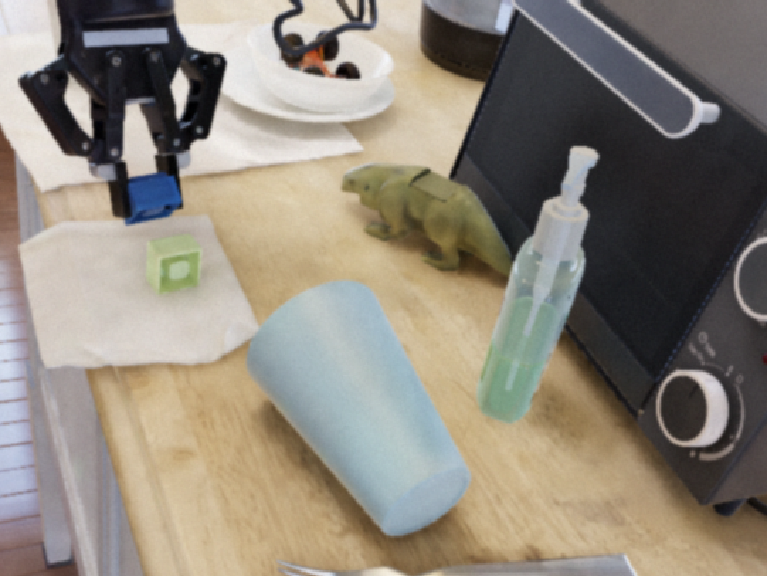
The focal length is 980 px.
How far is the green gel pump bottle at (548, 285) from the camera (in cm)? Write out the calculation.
Physical size ≈ 4.1 cm
Opposite edges: (511, 272), (575, 295)
Size in the image = √((575 − 511)² + (295 − 272)²) = 68 px
Distance from the camera = focal length × physical size / size in the image = 980 × 4.1 / 68 = 59.1 cm
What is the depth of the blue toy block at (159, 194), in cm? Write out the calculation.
Physical size ≈ 3.3 cm
Opposite edges: (129, 201), (178, 191)
Size in the image = √((178 − 129)² + (201 − 191)²) = 50 px
Distance from the camera = focal length × physical size / size in the image = 980 × 3.3 / 50 = 64.7 cm
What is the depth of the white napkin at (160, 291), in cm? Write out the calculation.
Physical size ≈ 14.2 cm
Opposite edges: (28, 298), (240, 287)
Size in the image = √((240 − 28)² + (298 − 287)²) = 212 px
Distance from the camera = focal length × physical size / size in the image = 980 × 14.2 / 212 = 65.6 cm
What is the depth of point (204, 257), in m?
0.70
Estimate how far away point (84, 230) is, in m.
0.70
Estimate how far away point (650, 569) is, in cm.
54.3
